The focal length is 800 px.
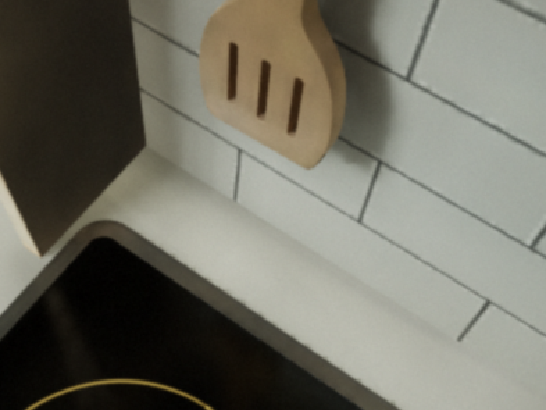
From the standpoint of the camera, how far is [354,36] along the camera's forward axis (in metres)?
0.209

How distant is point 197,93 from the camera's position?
0.275m

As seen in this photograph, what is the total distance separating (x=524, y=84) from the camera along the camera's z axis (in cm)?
18.8

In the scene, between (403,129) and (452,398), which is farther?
(452,398)

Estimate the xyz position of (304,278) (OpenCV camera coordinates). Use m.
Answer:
(0.012, 0.028, 0.303)

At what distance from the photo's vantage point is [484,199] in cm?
22.7

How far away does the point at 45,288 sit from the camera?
0.290 m

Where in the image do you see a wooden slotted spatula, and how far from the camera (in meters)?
(273, 53), 0.195 meters

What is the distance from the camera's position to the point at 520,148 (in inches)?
8.02

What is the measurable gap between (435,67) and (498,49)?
19mm

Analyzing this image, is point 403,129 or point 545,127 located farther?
point 403,129

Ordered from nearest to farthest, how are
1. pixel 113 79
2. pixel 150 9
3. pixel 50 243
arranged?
1. pixel 150 9
2. pixel 113 79
3. pixel 50 243

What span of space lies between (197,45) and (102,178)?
8.0 cm

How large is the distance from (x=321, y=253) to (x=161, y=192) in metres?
0.068

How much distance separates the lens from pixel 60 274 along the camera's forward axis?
29.3 centimetres

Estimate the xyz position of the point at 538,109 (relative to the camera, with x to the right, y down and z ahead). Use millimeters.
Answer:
(62, -22, 191)

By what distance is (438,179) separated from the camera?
0.232 meters
